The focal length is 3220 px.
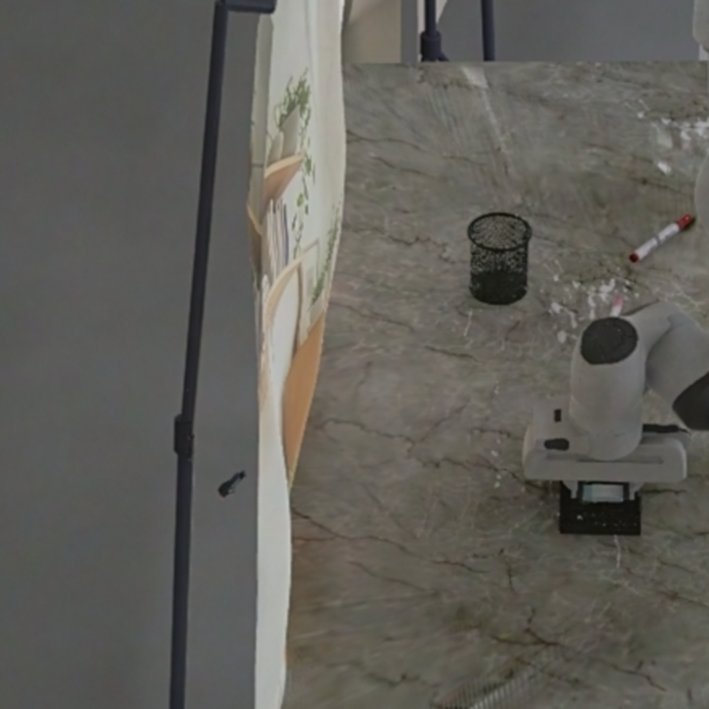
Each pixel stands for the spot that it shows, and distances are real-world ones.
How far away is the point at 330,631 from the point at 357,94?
1204mm

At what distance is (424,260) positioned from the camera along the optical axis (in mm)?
4503

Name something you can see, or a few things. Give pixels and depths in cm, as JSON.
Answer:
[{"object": "black mesh pen cup", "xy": [498, 287], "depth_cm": 444.5}]

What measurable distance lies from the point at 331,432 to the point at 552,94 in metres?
0.872

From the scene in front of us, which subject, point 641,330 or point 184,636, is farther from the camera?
point 641,330

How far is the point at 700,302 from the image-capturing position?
14.481ft

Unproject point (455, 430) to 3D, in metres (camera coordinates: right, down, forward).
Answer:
(0.131, 0.099, 4.197)

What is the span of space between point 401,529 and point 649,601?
0.332 metres

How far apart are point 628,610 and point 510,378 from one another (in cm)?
48.2

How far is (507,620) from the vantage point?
3.900 metres

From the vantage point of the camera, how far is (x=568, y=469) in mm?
3953

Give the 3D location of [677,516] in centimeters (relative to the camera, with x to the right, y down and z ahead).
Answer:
(40.6, 20.4, 405.1)

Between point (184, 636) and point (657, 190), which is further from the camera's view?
point (657, 190)

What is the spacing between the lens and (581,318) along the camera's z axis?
172.76 inches

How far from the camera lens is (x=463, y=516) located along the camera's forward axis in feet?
13.312

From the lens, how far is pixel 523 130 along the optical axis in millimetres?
4764

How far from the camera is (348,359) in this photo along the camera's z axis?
4323mm
